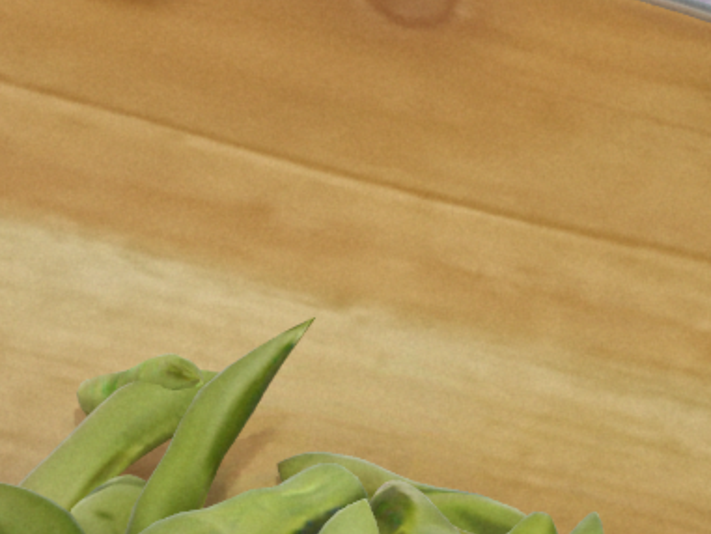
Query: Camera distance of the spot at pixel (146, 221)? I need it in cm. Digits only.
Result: 96.7
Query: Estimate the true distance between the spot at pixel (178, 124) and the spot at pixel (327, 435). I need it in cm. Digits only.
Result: 9.1
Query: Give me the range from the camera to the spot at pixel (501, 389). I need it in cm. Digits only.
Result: 93.3
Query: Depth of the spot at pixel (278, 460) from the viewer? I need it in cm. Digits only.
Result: 91.6
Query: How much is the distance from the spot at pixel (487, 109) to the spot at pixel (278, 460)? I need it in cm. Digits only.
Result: 10.6
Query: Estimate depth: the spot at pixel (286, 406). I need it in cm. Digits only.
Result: 92.8
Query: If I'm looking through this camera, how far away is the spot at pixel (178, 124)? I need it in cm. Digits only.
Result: 99.1
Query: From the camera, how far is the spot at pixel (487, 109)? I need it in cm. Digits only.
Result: 99.7
